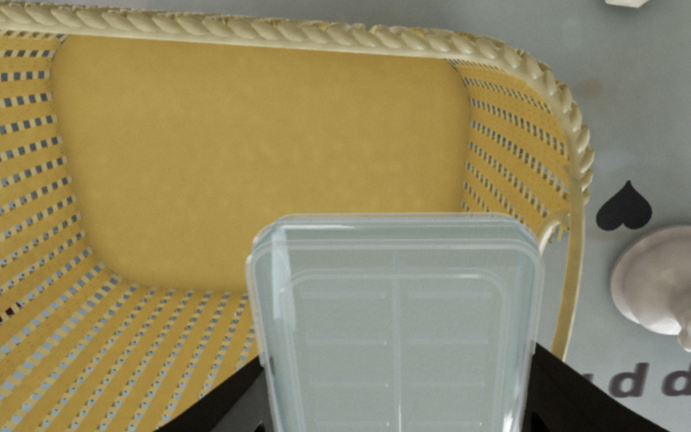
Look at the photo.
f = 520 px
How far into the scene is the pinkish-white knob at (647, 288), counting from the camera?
20.5 centimeters
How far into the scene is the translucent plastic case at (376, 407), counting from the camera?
10.2 centimeters
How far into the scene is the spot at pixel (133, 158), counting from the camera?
22.3 centimeters
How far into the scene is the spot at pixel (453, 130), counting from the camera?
20.3 centimeters
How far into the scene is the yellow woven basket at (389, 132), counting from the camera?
20.6 centimeters
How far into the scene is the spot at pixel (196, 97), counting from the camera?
20.9 centimeters
